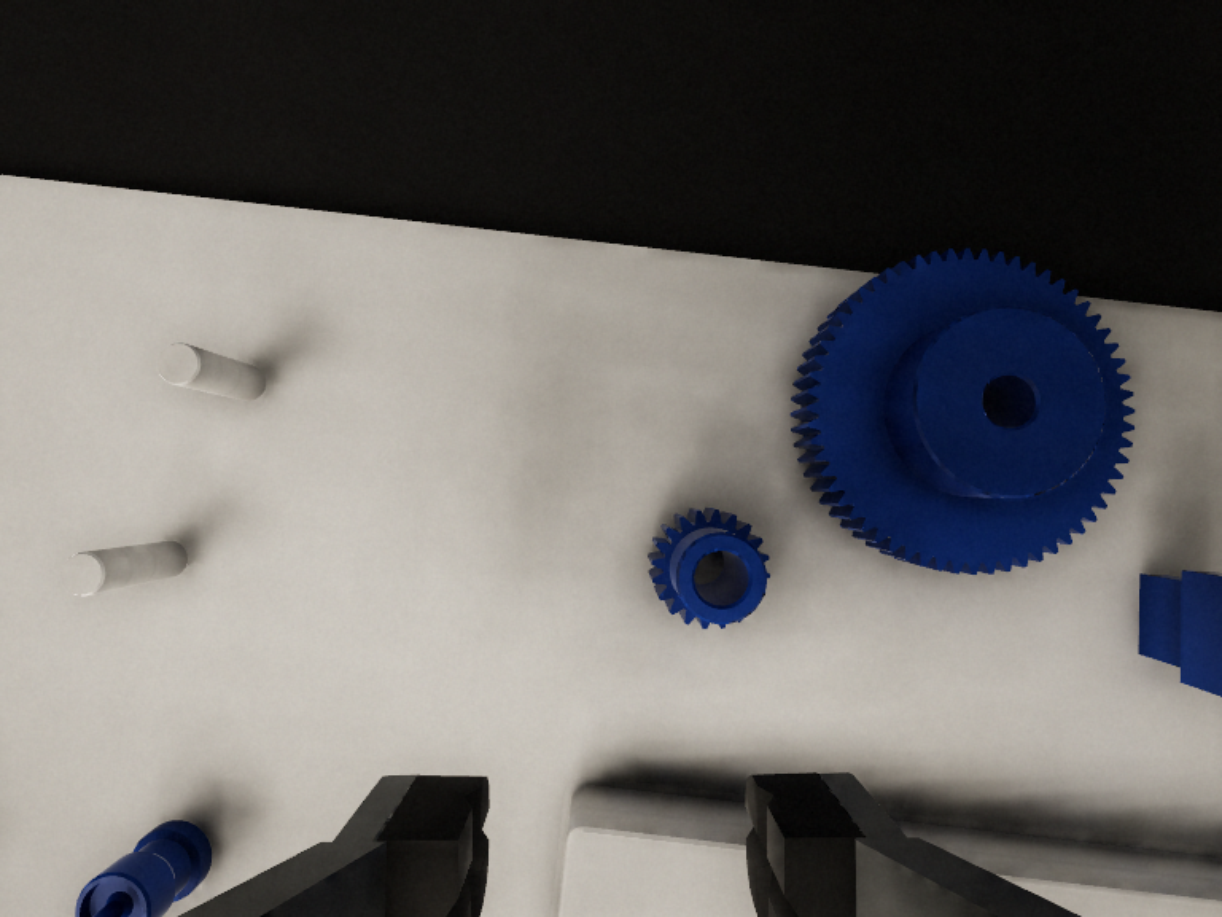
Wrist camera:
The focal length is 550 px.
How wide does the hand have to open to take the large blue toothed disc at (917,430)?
6.5 centimetres
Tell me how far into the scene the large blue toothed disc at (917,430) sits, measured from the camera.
9.5 centimetres
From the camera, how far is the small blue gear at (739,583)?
9.9 centimetres
